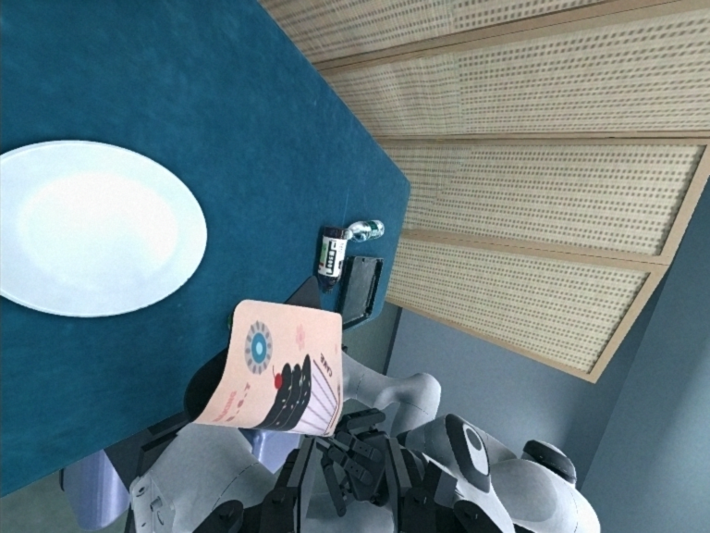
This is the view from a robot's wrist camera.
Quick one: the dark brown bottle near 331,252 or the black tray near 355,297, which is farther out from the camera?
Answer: black tray
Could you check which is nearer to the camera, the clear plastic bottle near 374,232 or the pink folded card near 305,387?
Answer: pink folded card
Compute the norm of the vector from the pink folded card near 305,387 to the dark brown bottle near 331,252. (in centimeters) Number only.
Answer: 42.8
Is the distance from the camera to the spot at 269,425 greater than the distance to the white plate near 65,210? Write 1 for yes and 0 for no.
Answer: 0
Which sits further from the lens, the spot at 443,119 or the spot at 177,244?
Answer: spot at 443,119
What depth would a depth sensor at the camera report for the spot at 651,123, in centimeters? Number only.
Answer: 81.5
